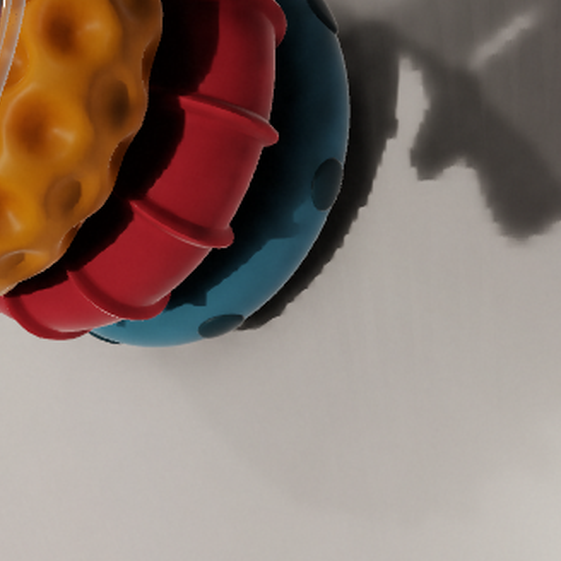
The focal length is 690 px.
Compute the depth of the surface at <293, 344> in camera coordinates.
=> Estimated at 154 millimetres.
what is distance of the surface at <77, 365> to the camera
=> The surface at <77, 365> sits about 194 millimetres away.
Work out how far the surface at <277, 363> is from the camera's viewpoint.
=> Roughly 156 millimetres from the viewpoint.
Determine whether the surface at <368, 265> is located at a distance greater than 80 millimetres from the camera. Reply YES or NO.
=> YES.
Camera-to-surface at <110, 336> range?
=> 157 millimetres.
